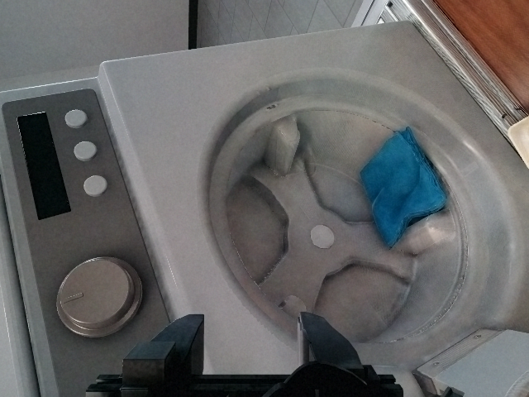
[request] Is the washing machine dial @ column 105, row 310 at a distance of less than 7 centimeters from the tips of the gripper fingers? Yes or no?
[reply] No
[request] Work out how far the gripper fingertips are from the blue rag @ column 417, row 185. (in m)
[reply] 0.289 meters
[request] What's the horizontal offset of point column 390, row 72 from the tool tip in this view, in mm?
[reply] 135 millimeters right
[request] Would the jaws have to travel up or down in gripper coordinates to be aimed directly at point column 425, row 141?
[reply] Up
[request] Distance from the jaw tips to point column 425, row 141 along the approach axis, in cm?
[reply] 21.0 centimeters
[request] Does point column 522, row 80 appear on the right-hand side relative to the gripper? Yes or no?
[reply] Yes
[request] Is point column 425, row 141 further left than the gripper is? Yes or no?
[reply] No
